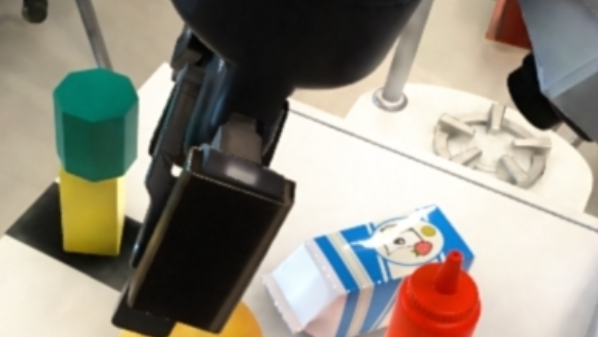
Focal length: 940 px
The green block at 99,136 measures 4 cm across.
